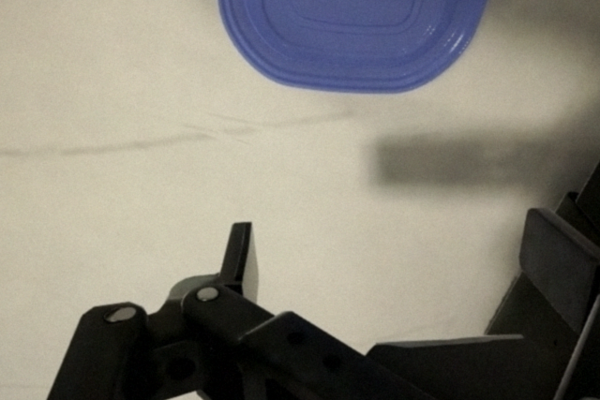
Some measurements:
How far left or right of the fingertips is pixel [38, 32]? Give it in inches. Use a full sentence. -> Taken left-right from the claw, pixel [38, 32] is located 5.6 in to the left.
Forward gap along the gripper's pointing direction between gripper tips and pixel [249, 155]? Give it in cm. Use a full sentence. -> The fingertips would draw level with pixel [249, 155] after a forward move of 10.2 cm.
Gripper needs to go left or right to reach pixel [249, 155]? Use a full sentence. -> Compared with the jaws, pixel [249, 155] is off to the left.
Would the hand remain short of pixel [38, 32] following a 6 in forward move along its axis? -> no
